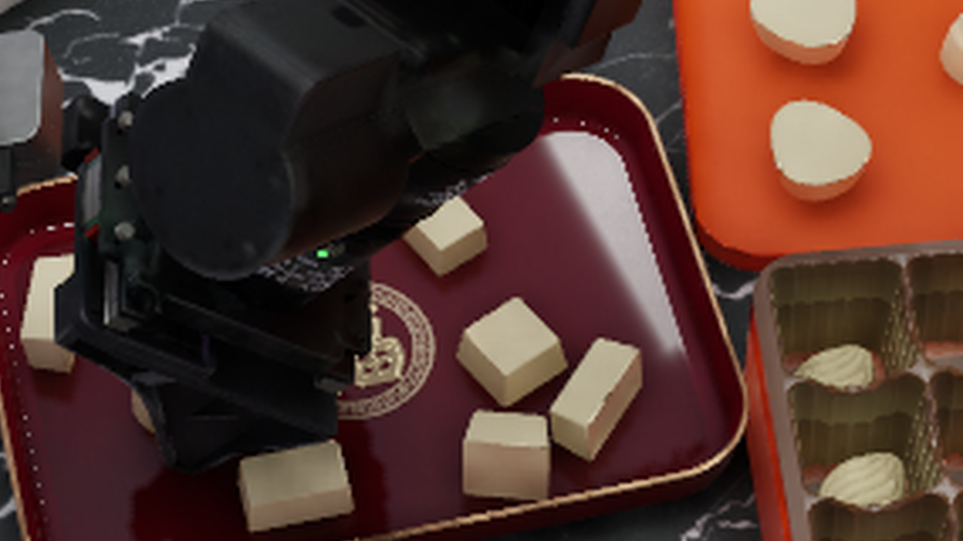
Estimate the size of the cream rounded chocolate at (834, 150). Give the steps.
Real size ≈ 3.3 cm
Endpoints: (773, 150), (871, 150)
Apparent size = 871 - 773 = 98 px
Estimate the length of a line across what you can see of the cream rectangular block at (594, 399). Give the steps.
Real size ≈ 3.9 cm
Endpoints: (564, 445), (631, 345)
Apparent size = √((631 - 564)² + (445 - 345)²) = 120 px
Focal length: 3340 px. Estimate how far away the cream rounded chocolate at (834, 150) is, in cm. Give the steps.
Depth = focal length · real size / apparent size = 3340 · 3.3 / 98 = 112.5 cm
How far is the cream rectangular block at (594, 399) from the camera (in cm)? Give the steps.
Depth = focal length · real size / apparent size = 3340 · 3.9 / 120 = 108.5 cm
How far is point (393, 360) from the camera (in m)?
1.120
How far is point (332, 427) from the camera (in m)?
1.039
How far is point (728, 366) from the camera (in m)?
1.088
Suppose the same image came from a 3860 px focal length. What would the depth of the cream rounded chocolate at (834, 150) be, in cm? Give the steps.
Depth = focal length · real size / apparent size = 3860 · 3.3 / 98 = 130.0 cm
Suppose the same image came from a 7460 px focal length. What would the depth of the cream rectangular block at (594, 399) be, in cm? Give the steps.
Depth = focal length · real size / apparent size = 7460 · 3.9 / 120 = 242.4 cm
